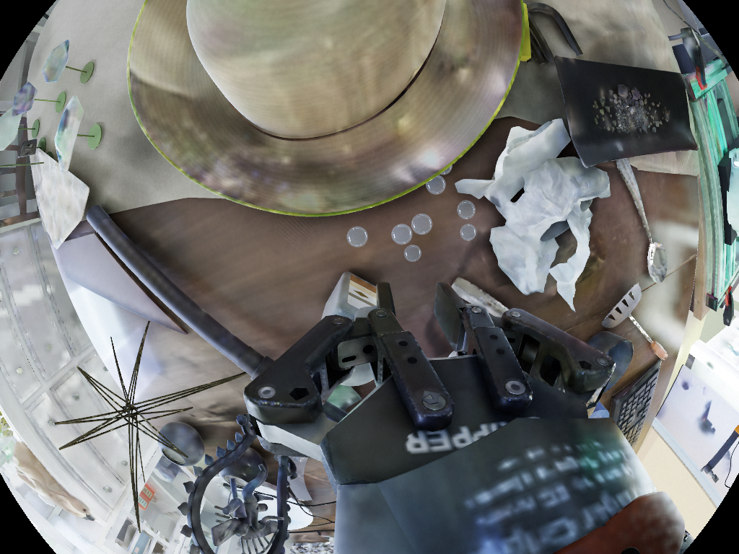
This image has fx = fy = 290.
Relative to the camera, the flat pointed slab at (87, 252) is deeper than the black curved pan at (623, 97) by 65 mm.
Along the camera's viewing axis, the white panel at (79, 397) is 758 mm out.
Taking depth into account, the long dark pole at (101, 221) and the dark metal statue at (252, 508) are 341 mm apart.
